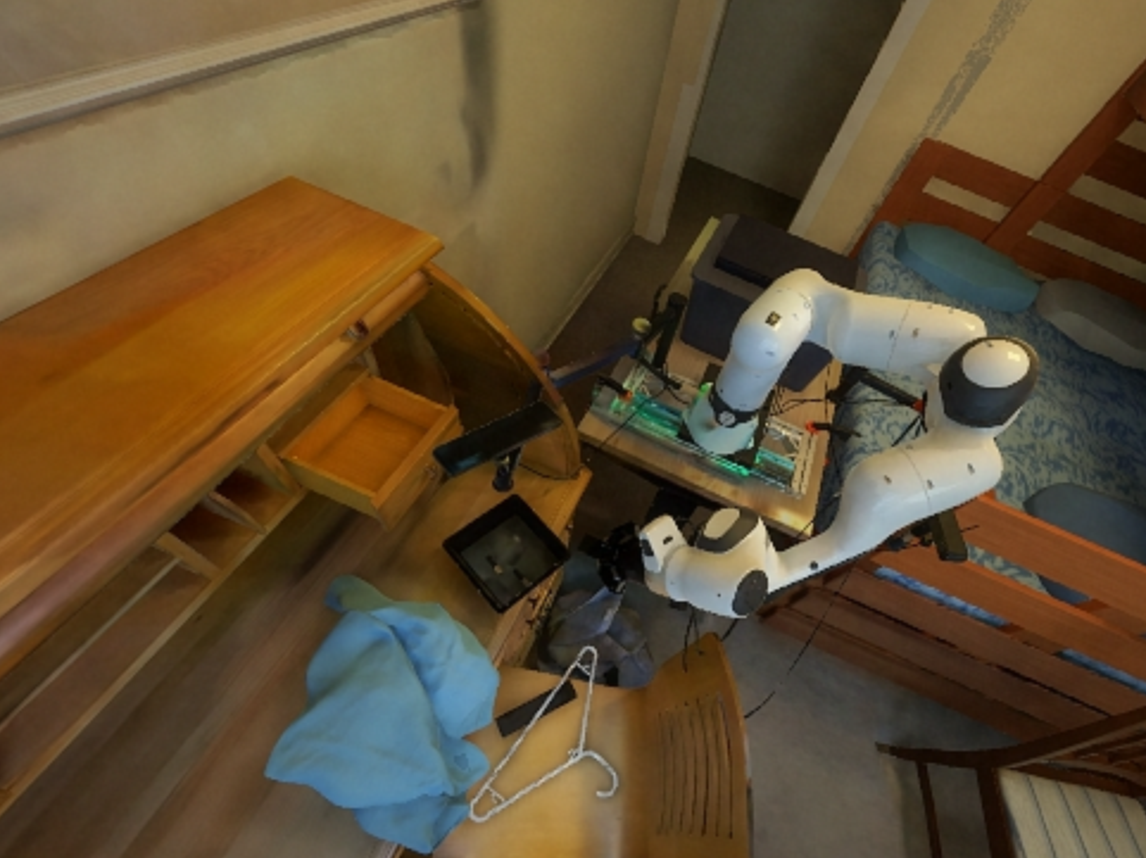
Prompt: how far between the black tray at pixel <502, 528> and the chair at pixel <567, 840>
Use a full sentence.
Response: The Euclidean distance from the black tray at pixel <502, 528> to the chair at pixel <567, 840> measures 66.6 centimeters.

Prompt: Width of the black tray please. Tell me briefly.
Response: The black tray measures 16.8 centimeters across.

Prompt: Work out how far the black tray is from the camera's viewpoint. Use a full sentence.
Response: The distance between the camera and the black tray comes out to 90.4 centimeters.

